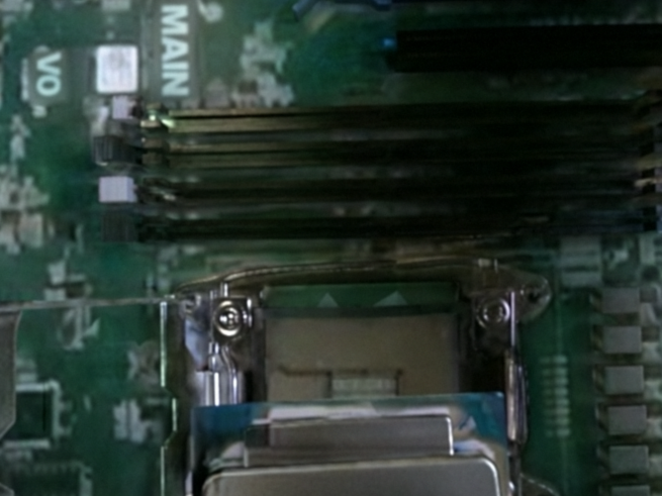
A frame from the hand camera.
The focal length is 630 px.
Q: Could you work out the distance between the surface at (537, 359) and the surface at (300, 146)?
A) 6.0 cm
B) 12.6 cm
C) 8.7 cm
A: C
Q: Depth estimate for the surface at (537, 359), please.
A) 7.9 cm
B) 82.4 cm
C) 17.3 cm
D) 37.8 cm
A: C
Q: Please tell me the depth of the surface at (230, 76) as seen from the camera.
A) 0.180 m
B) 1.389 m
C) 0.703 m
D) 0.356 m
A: A
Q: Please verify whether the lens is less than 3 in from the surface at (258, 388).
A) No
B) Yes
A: A
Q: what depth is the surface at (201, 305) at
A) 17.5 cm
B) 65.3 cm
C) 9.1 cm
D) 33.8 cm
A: A
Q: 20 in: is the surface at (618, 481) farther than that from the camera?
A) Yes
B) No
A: B
